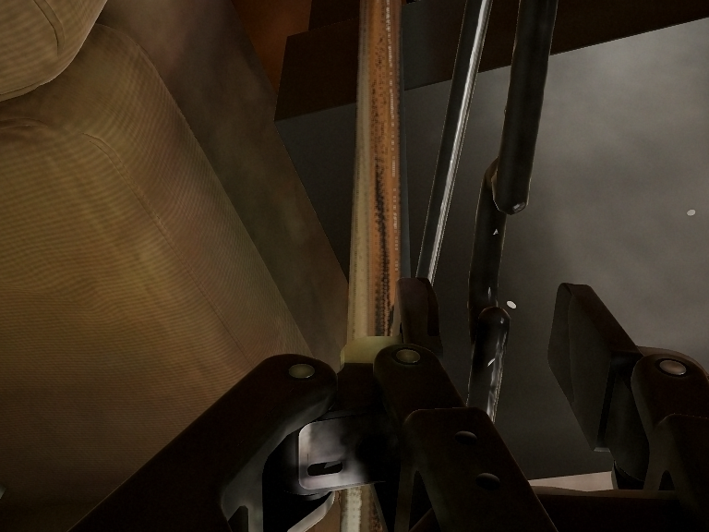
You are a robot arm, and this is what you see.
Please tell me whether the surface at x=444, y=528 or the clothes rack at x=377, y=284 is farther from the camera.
the clothes rack at x=377, y=284
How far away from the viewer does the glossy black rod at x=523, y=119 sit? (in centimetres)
13.6 centimetres
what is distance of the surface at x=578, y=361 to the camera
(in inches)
6.1 inches
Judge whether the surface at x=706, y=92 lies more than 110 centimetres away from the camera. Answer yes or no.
no
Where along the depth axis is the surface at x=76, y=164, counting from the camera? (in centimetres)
47.5 centimetres
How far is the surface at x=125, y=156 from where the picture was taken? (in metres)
0.490 metres
